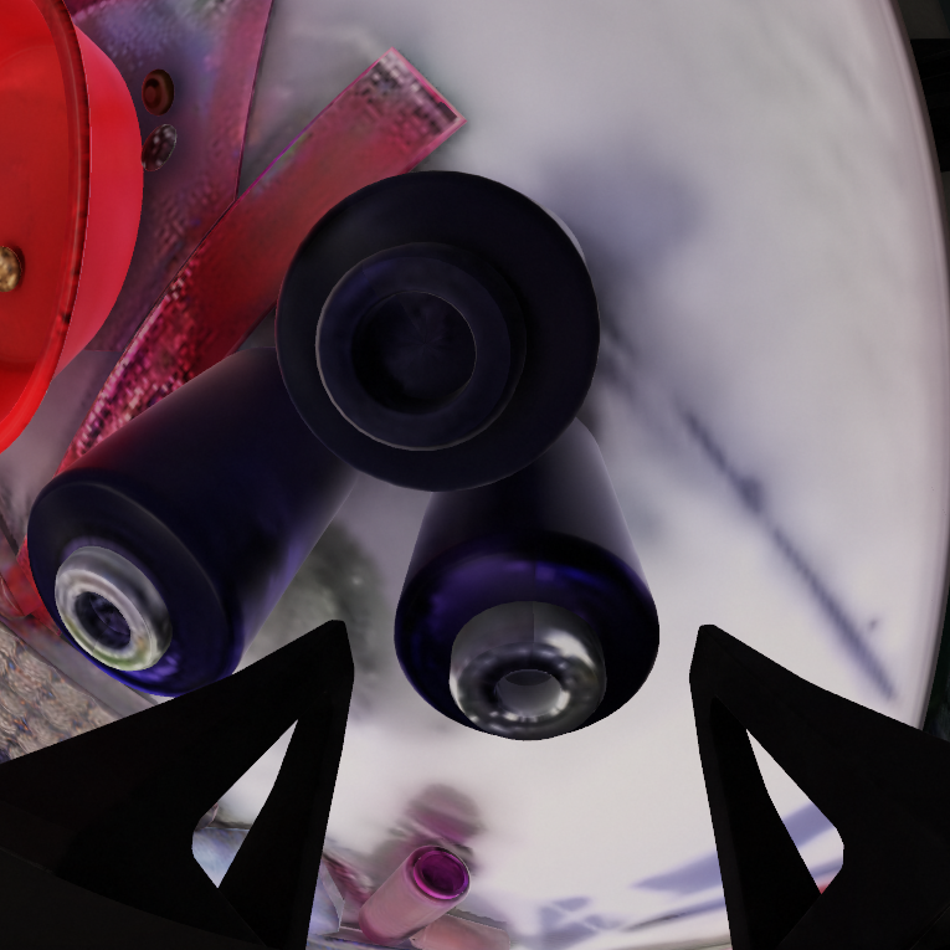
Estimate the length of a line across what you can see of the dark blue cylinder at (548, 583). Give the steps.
Actual size ≈ 4.6 cm
Edges: (393, 640), (636, 552)
Size in the image = √((636 - 393)² + (640 - 552)²) = 258 px
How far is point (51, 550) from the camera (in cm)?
8.8
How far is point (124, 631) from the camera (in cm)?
9.4
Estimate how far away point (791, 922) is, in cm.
7.0
